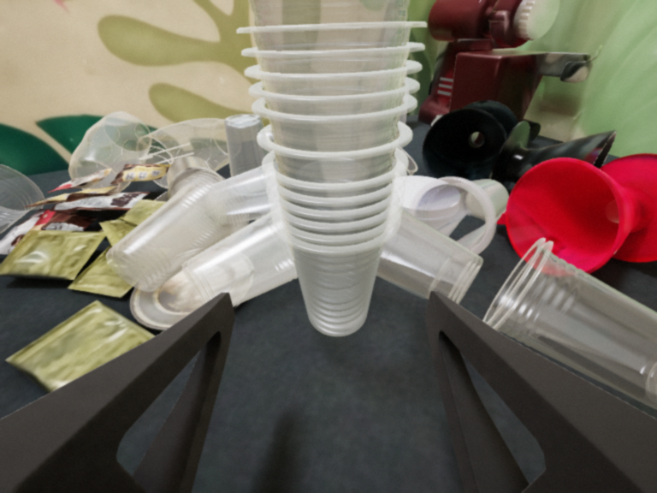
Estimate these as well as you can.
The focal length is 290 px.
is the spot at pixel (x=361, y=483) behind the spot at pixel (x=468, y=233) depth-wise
no
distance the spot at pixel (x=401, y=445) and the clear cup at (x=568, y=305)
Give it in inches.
approximately 4.3 in
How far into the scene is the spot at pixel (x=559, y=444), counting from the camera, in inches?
approximately 2.0 in
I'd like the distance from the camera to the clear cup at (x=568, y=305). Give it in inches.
approximately 5.7 in
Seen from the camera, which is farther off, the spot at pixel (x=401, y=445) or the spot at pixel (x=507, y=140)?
the spot at pixel (x=507, y=140)
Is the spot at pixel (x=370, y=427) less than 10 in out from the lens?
yes
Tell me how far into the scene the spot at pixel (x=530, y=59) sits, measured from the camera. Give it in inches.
approximately 16.2 in
